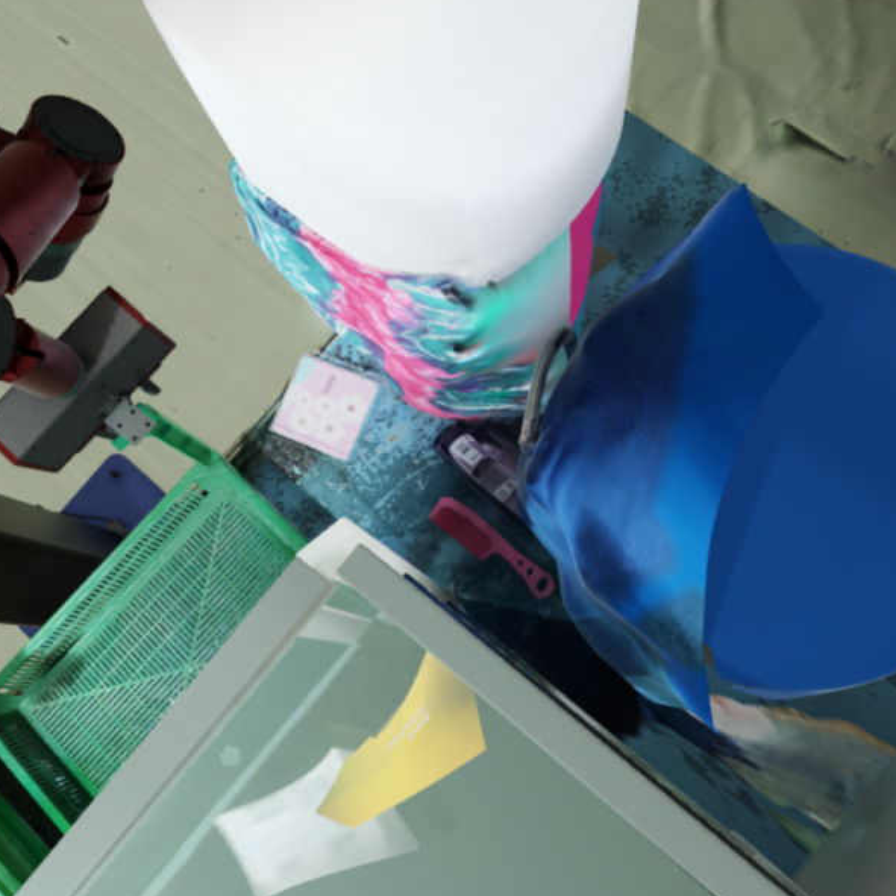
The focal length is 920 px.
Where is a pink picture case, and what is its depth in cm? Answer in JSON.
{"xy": [322, 414], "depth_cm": 110.4}
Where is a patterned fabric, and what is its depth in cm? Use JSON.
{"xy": [479, 335], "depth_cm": 76.0}
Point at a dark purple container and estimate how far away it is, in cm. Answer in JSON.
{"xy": [499, 488], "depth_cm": 102.1}
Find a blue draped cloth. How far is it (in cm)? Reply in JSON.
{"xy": [681, 446], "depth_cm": 67.2}
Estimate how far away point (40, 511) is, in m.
1.644
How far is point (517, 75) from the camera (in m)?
0.490
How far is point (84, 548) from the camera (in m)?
1.650
